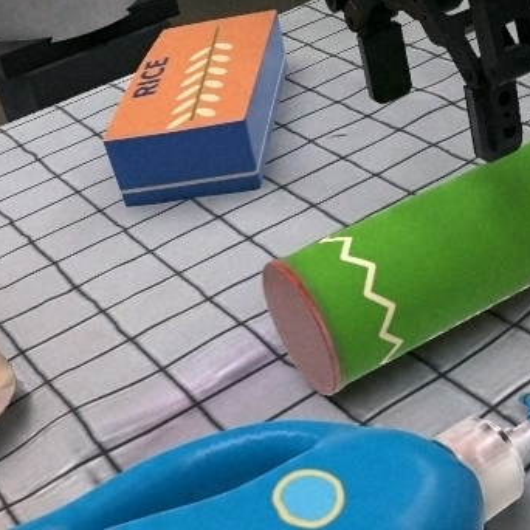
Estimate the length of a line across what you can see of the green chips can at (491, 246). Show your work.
Real size ≈ 6.5 cm
Opposite edges: (457, 175), (514, 294)
Size in pixels = √((514 − 457)² + (294 − 175)²) = 132 px
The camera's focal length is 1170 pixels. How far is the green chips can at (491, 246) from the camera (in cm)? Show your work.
Depth = focal length × real size ÷ size in pixels = 1170 × 6.5 ÷ 132 = 57.6 cm
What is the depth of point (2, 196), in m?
0.804
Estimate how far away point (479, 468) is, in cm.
43.4
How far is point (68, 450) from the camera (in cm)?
54.3
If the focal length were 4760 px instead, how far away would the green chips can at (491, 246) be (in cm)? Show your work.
Depth = focal length × real size ÷ size in pixels = 4760 × 6.5 ÷ 132 = 234.4 cm
